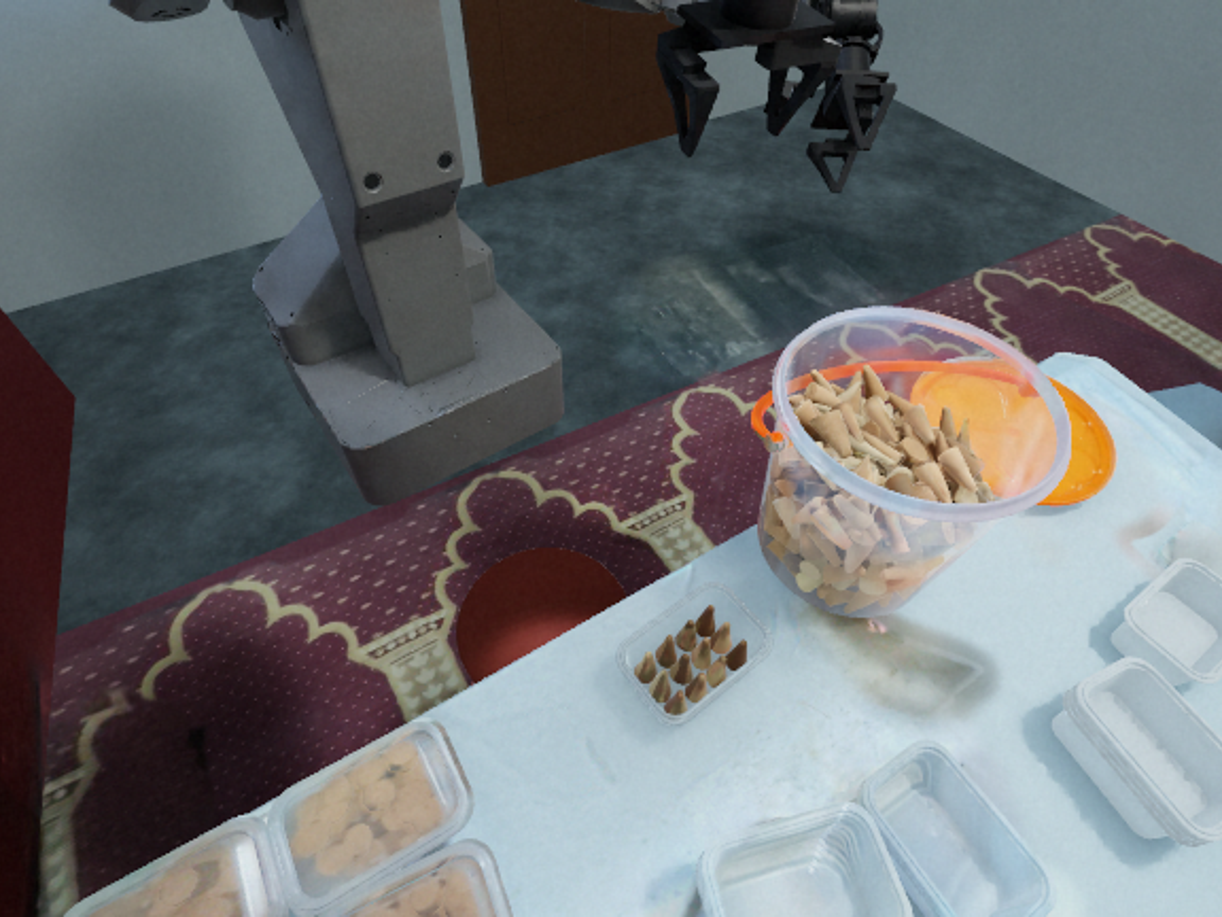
From where the picture was taken, the filled container near (423, 790) is about forty-four centimetres away.
The clear bucket near (913, 368) is roughly twenty-five centimetres across.
The filled container near (423, 790) and the clear bucket near (913, 368) sit about fifty centimetres from each other.
